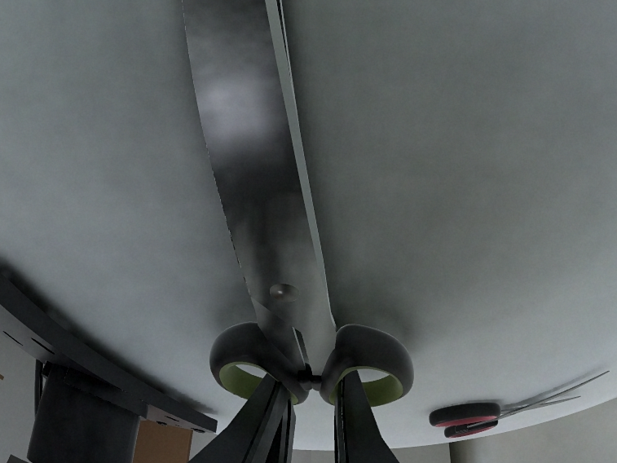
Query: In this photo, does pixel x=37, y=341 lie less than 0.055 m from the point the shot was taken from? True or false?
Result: False
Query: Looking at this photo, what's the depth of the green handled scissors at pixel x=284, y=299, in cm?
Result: Roughly 5.5 cm.
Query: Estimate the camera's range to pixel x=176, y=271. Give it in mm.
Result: I'd say 75 mm.
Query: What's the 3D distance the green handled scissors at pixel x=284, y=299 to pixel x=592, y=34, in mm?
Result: It comes to 67 mm.
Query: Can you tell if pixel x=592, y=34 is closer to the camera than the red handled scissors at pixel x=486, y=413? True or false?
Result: True
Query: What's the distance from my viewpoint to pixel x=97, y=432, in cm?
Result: Approximately 11.3 cm.
